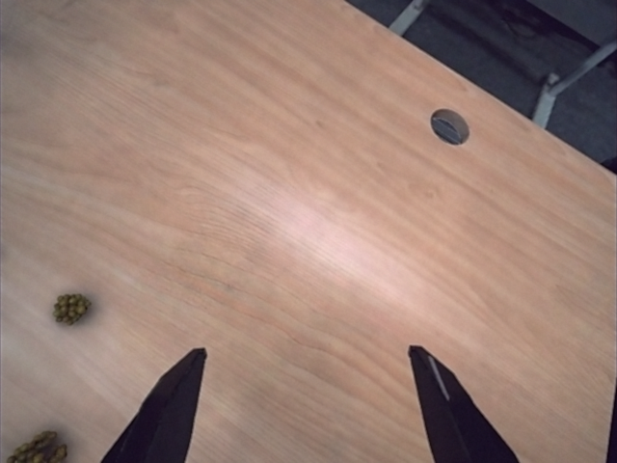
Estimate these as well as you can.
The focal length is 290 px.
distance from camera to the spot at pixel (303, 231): 25.8 centimeters.
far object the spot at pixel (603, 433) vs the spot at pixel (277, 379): The spot at pixel (603, 433).
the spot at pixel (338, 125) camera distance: 30.2 centimeters.
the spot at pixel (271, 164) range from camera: 27.3 centimeters.
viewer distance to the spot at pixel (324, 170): 28.2 centimeters.
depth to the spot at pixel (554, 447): 24.1 centimeters.
